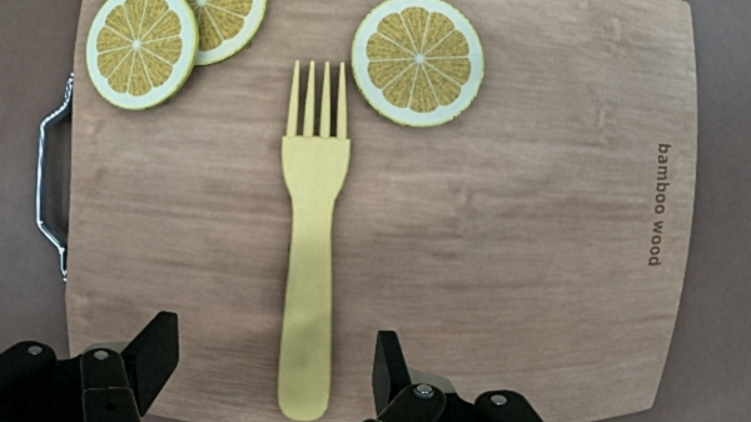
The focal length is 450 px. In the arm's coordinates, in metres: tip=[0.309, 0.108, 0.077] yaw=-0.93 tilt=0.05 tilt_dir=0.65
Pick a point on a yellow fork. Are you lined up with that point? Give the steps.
Yellow fork: at (318, 157)
Where the gripper would land: (285, 311)
Gap right in the image ≈ 0.009 m
Gap up in the image ≈ 0.068 m
Image right, in the arm's axes = (cos(yaw), sin(yaw)) = (cos(-0.93), sin(-0.93)) = (0.598, -0.802)
Image up, in the arm's axes = (-sin(yaw), cos(yaw)) = (0.802, 0.598)
Move = gap right * image right + gap up * image up = 0.009 * (0.598, -0.802) + 0.068 * (0.802, 0.598) = (0.060, 0.033) m
New position = tip + move = (0.309, 0.108) + (0.060, 0.033) = (0.369, 0.141) m
Length of the move = sqrt(0.060^2 + 0.033^2) = 0.068 m
Lined up (within 0.02 m)? 0.068 >= 0.02, so no
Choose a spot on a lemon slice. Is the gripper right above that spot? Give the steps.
Lemon slice: at (398, 44)
Where the gripper would land: (285, 311)
Gap right in the image ≈ 0.041 m
Gap up in the image ≈ 0.117 m
Image right, in the arm's axes = (cos(yaw), sin(yaw)) = (cos(-0.93), sin(-0.93)) = (0.598, -0.802)
Image up, in the arm's axes = (-sin(yaw), cos(yaw)) = (0.802, 0.598)
Move = gap right * image right + gap up * image up = 0.041 * (0.598, -0.802) + 0.117 * (0.802, 0.598) = (0.118, 0.037) m
New position = tip + move = (0.309, 0.108) + (0.118, 0.037) = (0.427, 0.145) m
Length of the move = sqrt(0.118^2 + 0.037^2) = 0.124 m
Lined up (within 0.02 m)? 0.124 >= 0.02, so no
